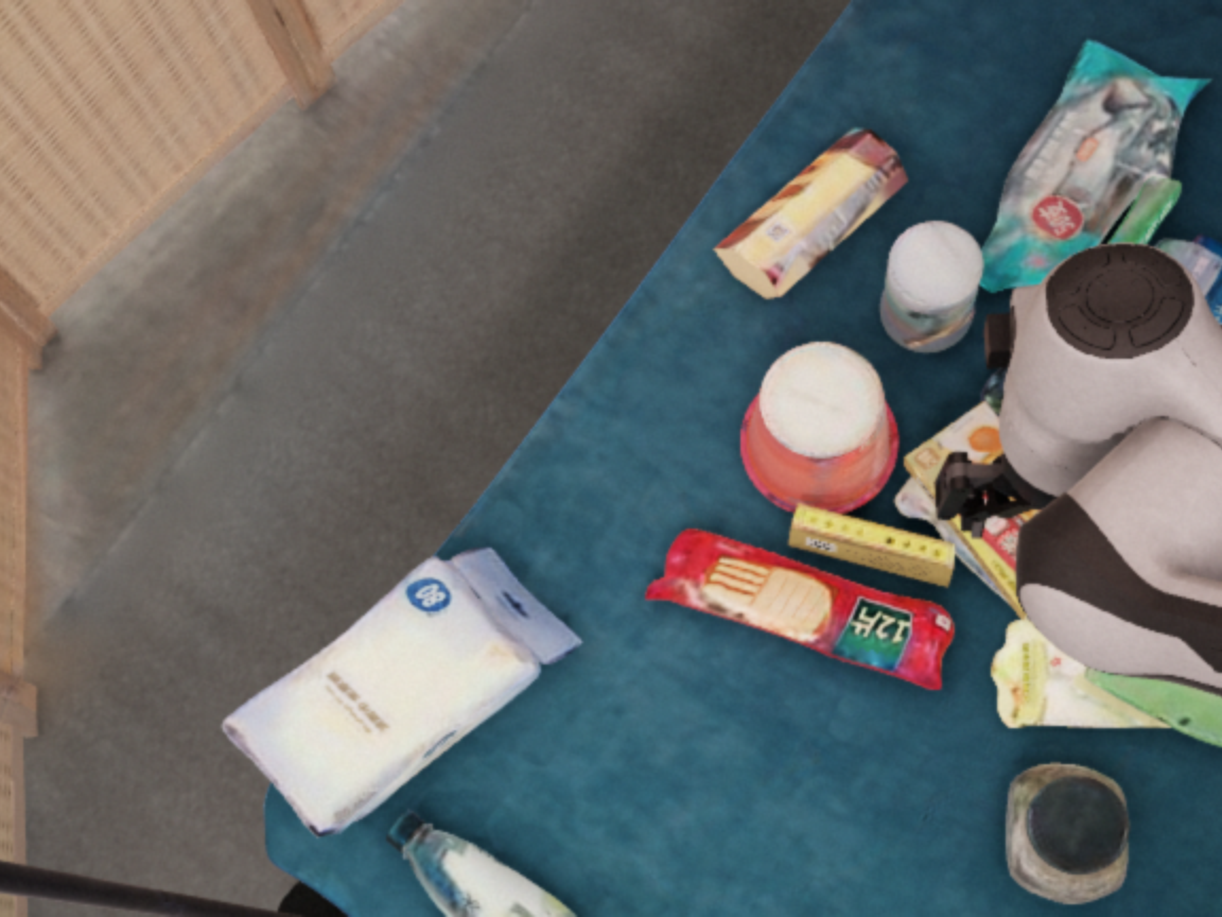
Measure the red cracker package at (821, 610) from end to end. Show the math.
Actual size ≈ 21.7 cm
Opposite edges: (666, 561), (946, 650)
Size in the image = √((946 - 666)² + (650 - 561)²) = 294 px
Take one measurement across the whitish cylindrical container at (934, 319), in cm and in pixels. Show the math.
Actual size ≈ 6.8 cm
Opposite edges: (880, 312), (969, 324)
Size in the image = √((969 - 880)² + (324 - 312)²) = 90 px
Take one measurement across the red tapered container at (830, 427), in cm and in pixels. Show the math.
Actual size ≈ 11.8 cm
Opposite edges: (743, 427), (896, 427)
Size in the image = 896 - 743 = 153 px
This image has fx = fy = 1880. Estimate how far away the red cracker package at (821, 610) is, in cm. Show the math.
Distance = focal length · actual size / size in the image = 1880 · 21.7 / 294 = 138.8 cm
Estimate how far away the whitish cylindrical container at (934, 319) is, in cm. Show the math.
Distance = focal length · actual size / size in the image = 1880 · 6.8 / 90 = 142.0 cm
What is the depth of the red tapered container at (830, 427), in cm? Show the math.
Distance = focal length · actual size / size in the image = 1880 · 11.8 / 153 = 145.0 cm
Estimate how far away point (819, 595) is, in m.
1.404
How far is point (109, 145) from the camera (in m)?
2.272
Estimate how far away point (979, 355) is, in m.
1.479
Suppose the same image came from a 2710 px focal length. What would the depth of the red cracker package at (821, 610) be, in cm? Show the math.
Distance = focal length · actual size / size in the image = 2710 · 21.7 / 294 = 200.0 cm
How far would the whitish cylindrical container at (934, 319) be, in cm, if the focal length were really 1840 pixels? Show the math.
Distance = focal length · actual size / size in the image = 1840 · 6.8 / 90 = 139.0 cm
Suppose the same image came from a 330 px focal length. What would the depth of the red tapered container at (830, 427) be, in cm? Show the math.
Distance = focal length · actual size / size in the image = 330 · 11.8 / 153 = 25.5 cm
